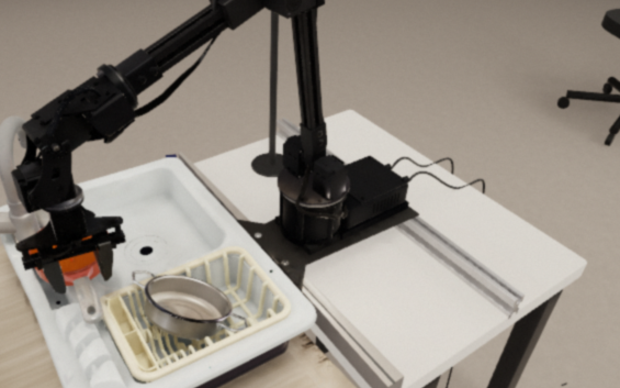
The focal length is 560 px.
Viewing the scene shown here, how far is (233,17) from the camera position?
0.546 m

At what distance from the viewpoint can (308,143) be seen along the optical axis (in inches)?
28.68

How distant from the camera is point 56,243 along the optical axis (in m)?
0.545

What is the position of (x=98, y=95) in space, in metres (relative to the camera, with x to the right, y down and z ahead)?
(-0.182, -0.085, 0.482)

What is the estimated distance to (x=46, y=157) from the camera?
481 mm

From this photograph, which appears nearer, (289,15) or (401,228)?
(289,15)

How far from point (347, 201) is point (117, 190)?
338 millimetres

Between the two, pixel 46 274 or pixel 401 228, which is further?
pixel 401 228

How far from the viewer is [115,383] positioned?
20.93 inches

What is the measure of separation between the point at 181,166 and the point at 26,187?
0.368 m

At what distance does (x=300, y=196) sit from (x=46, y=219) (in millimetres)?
332

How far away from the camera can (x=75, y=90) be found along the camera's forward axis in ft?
1.551

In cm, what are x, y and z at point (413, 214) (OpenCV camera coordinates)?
(15.9, 3.2, 87.3)

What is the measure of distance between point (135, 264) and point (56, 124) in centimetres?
32.7

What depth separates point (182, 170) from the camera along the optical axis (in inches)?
33.19

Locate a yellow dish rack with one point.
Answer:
(131,354)

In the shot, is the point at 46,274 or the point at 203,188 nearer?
the point at 46,274

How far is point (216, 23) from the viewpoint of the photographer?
0.551 meters

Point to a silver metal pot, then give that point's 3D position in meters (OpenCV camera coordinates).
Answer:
(180, 308), at (-0.151, 0.133, 0.651)
